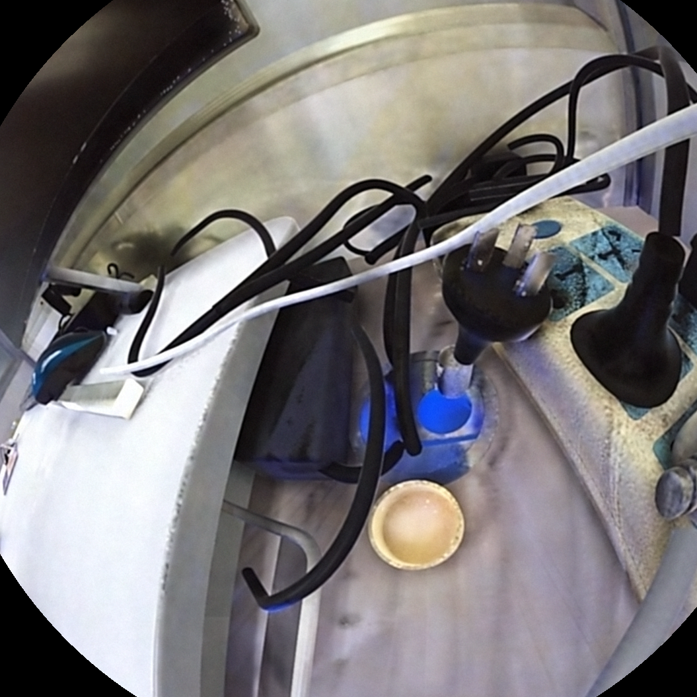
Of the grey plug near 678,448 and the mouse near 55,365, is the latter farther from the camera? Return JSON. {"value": true}
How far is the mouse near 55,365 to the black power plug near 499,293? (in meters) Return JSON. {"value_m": 0.292}
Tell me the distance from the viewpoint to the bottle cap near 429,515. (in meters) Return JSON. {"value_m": 0.088}
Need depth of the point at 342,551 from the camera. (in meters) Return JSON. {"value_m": 0.047}
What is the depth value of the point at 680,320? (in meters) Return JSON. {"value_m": 0.052}
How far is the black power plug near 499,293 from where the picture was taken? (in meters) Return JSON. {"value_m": 0.070}
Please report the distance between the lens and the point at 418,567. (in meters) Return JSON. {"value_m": 0.068}
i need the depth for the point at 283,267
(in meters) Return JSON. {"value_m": 0.113}
